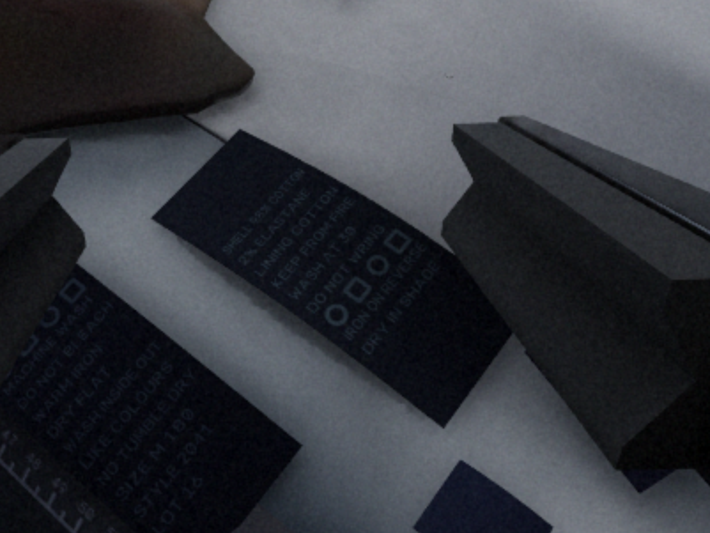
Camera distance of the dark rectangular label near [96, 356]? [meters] 0.151 m, roughly.
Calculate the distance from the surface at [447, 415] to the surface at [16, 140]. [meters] It's about 0.114 m.
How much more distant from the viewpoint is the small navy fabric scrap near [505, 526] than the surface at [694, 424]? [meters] The gap is 0.086 m.
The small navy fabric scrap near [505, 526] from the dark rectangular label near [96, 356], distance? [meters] approx 0.104 m
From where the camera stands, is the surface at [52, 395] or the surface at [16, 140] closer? The closer one is the surface at [16, 140].
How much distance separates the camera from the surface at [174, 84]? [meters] Estimated at 0.194 m.
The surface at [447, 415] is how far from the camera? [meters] It's roughly 0.160 m from the lens.
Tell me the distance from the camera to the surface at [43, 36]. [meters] I'd estimate 0.191 m.
